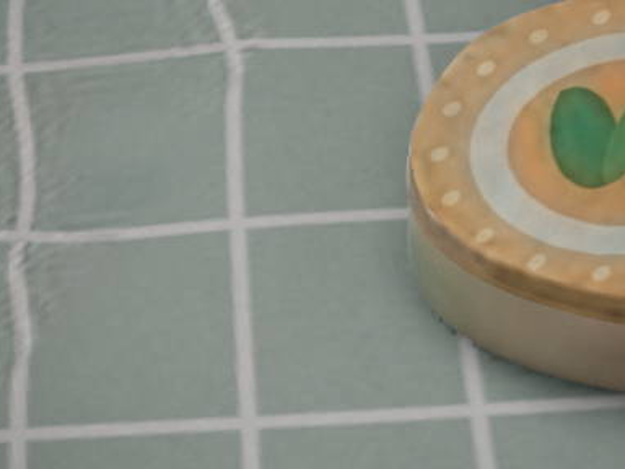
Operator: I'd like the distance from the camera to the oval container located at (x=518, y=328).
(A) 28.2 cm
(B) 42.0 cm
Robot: (B) 42.0 cm
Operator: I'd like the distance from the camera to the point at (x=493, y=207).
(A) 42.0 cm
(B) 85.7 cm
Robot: (A) 42.0 cm
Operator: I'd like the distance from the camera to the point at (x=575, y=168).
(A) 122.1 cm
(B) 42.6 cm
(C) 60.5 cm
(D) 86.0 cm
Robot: (B) 42.6 cm
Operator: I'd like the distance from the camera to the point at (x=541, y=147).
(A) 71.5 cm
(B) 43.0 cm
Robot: (B) 43.0 cm
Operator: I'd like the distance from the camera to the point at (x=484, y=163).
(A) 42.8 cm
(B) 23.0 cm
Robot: (A) 42.8 cm
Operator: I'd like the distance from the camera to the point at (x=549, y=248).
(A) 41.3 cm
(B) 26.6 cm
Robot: (A) 41.3 cm
